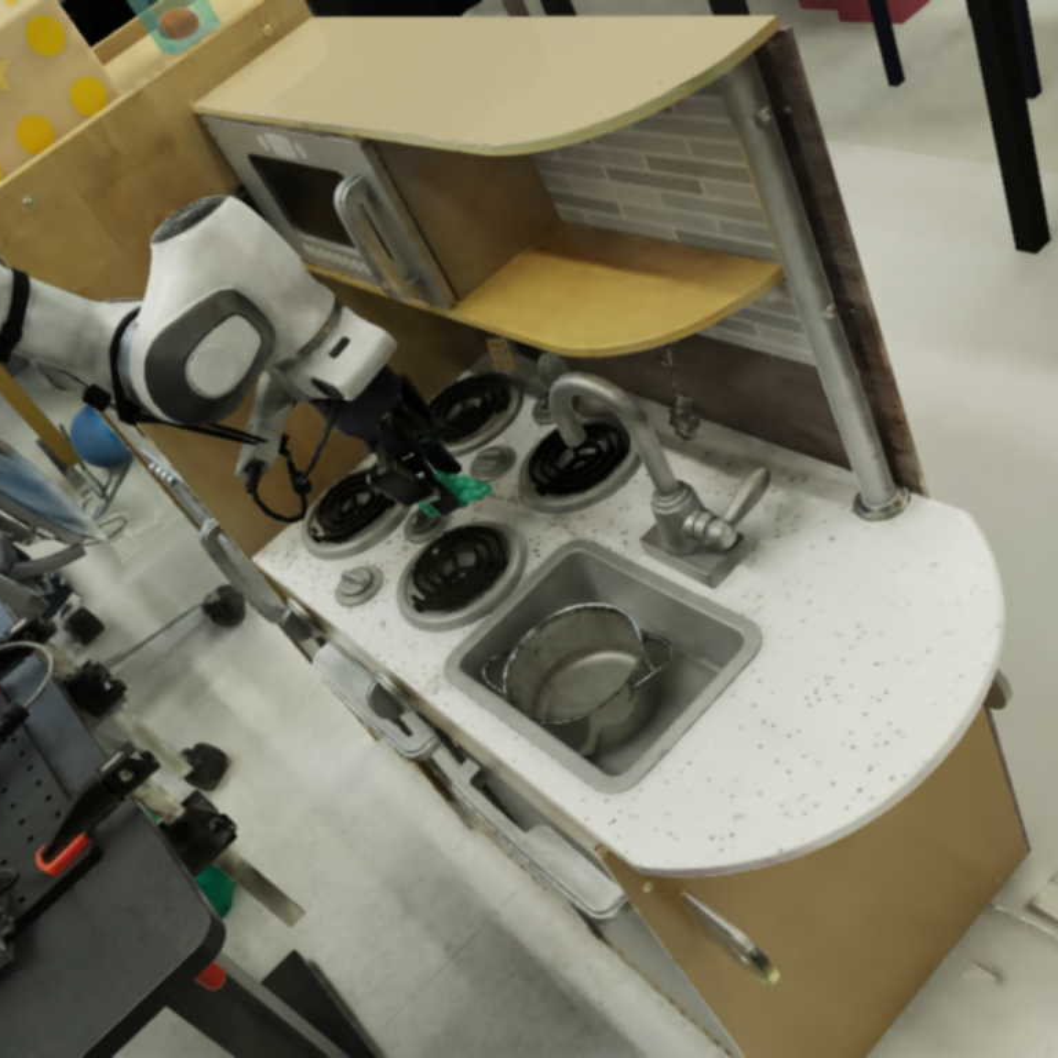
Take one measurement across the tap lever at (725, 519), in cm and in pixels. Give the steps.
Real span ≈ 8.0 cm
Edge pixels: (701, 544), (769, 475)
Span in the image = √((769 − 701)² + (544 − 475)²) = 97 px
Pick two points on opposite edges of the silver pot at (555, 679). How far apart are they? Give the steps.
Real span ≈ 13.4 cm
Edge pixels: (529, 629), (647, 714)
Span in the image = √((647 − 529)² + (714 − 629)²) = 145 px
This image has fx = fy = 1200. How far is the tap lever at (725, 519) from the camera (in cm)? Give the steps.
Distance from the camera = focal length × real span ÷ span in the image = 1200 × 8.0 ÷ 97 = 99.0 cm
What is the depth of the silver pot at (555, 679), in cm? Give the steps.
Distance from the camera = focal length × real span ÷ span in the image = 1200 × 13.4 ÷ 145 = 110.9 cm
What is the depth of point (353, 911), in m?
1.671
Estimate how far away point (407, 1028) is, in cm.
150.6
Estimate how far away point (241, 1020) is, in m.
1.163
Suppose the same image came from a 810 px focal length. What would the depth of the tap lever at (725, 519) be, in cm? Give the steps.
Distance from the camera = focal length × real span ÷ span in the image = 810 × 8.0 ÷ 97 = 66.8 cm
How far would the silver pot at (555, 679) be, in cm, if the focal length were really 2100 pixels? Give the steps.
Distance from the camera = focal length × real span ÷ span in the image = 2100 × 13.4 ÷ 145 = 194.1 cm
